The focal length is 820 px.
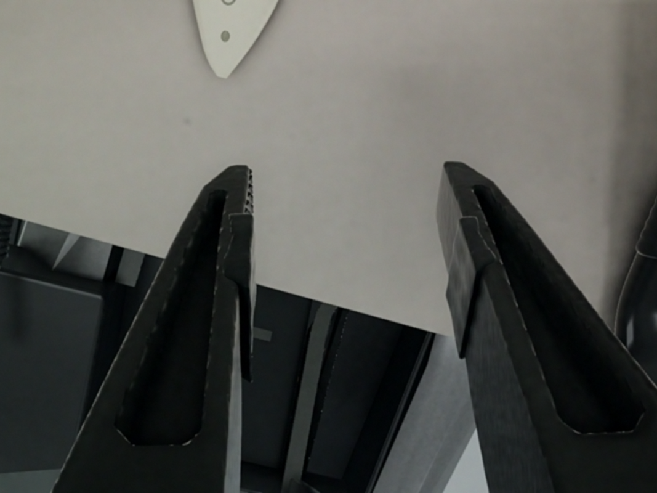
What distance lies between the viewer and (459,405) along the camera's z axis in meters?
0.838

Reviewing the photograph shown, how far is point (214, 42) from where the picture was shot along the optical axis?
0.178 metres

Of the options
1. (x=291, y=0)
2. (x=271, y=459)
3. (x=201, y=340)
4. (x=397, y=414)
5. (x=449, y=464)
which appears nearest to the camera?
(x=201, y=340)

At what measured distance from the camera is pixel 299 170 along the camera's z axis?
191mm

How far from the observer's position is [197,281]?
10.3cm

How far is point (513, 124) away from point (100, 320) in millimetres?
649

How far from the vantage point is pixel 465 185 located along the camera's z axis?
0.113m

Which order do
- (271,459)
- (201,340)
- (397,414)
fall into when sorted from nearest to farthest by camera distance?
(201,340) < (271,459) < (397,414)

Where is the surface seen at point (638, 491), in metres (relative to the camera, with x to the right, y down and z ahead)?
(0.027, 0.021, 0.071)

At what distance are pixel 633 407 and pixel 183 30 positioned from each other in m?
0.132

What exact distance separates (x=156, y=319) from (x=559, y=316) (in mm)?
46

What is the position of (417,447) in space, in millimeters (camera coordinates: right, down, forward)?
(92, 209, 855)

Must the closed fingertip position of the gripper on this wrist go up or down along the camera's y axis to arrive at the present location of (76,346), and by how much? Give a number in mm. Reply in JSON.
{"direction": "down", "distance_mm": 100}

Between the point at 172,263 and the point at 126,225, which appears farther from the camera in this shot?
the point at 126,225

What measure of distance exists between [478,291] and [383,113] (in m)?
0.094

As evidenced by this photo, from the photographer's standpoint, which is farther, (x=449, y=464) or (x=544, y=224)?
(x=449, y=464)

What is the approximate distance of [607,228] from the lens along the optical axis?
0.197 meters

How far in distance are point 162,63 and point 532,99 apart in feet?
0.275

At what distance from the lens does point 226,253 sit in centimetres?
9.9

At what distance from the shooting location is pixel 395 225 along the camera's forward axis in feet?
0.642

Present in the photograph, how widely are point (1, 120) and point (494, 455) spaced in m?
0.142

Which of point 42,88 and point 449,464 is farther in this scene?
point 449,464

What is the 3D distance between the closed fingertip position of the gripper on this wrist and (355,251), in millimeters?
77

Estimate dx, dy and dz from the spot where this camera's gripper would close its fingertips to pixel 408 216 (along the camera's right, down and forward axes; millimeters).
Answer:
(16, -3, 73)

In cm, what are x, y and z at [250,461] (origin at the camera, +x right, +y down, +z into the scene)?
(-6.5, 17.9, 68.0)

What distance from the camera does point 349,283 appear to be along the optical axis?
20.0 cm

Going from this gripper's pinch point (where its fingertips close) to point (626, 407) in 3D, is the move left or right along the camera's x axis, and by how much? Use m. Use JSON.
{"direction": "right", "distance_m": 0.027}
